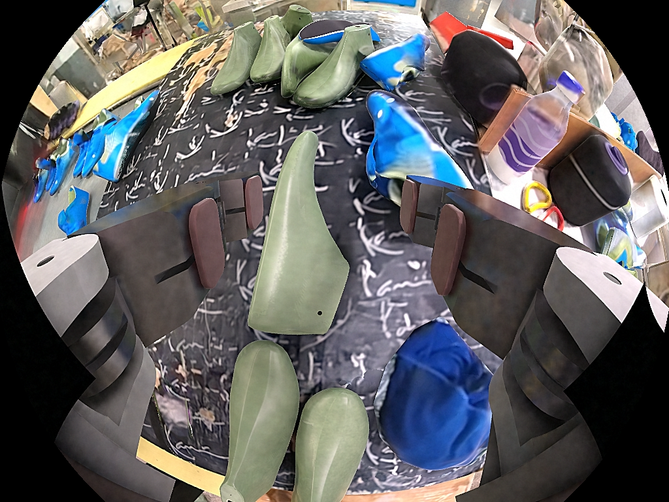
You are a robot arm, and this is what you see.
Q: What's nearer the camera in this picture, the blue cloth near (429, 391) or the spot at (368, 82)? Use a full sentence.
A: Depth-wise, of the blue cloth near (429, 391) and the spot at (368, 82), the nearer is the blue cloth near (429, 391).
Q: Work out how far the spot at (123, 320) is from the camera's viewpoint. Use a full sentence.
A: From the lens, the spot at (123, 320) is about 3.5 cm away.
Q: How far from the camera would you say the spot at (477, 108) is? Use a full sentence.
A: From where the picture was taken, the spot at (477, 108) is about 31.4 cm away.
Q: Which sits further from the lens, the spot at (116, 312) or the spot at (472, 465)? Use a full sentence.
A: Seen from the camera, of the spot at (472, 465) and the spot at (116, 312) the further one is the spot at (472, 465).
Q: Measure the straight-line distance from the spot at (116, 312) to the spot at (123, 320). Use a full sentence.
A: The segment joining the spot at (116, 312) and the spot at (123, 320) has a length of 0.5 cm.
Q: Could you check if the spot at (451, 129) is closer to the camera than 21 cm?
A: nope
